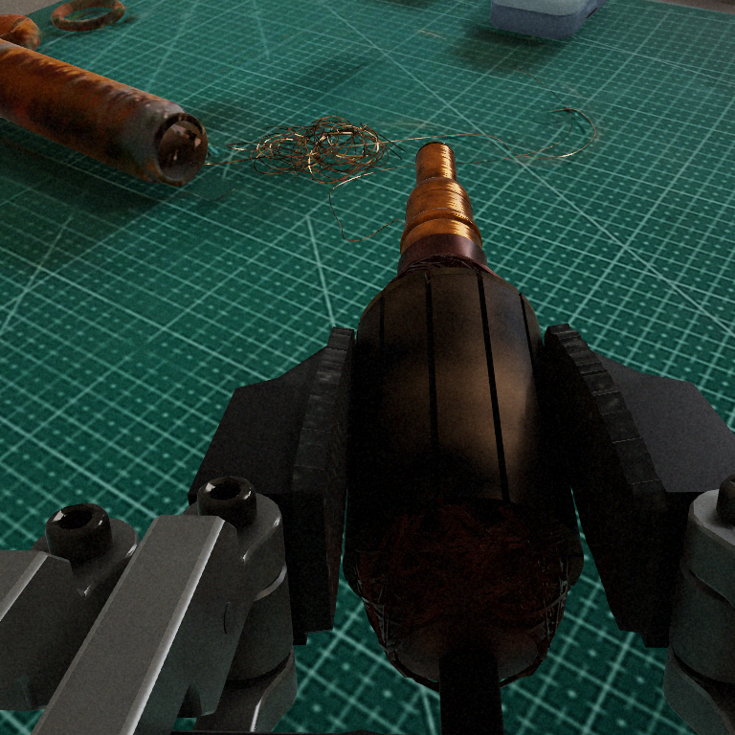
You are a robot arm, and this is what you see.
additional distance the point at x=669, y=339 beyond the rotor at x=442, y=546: 13.0 cm
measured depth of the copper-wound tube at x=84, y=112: 28.4 cm
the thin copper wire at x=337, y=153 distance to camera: 29.0 cm
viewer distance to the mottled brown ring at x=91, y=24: 40.0 cm
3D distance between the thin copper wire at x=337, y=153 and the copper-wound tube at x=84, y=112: 9.2 cm
